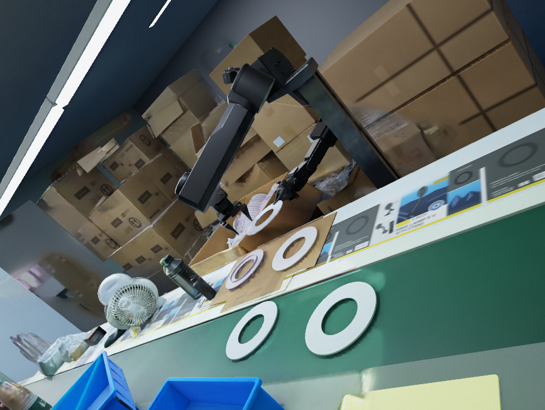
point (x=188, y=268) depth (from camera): 1.65 m
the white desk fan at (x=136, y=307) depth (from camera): 1.84 m
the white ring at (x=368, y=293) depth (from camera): 0.86 m
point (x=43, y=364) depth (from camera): 2.54 m
